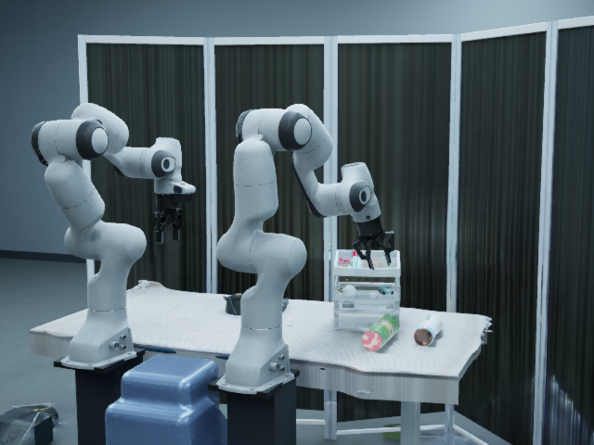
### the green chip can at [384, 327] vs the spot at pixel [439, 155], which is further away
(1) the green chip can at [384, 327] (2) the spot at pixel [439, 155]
(2)

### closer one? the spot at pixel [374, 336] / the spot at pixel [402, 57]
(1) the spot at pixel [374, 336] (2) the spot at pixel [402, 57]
(1)

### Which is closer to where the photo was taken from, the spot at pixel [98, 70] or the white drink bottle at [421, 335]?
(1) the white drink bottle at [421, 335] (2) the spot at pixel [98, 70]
(1)

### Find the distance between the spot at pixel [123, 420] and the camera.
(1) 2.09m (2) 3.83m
(1)

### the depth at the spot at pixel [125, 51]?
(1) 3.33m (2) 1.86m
(1)

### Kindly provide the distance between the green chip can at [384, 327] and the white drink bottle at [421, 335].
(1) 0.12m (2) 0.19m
(1)

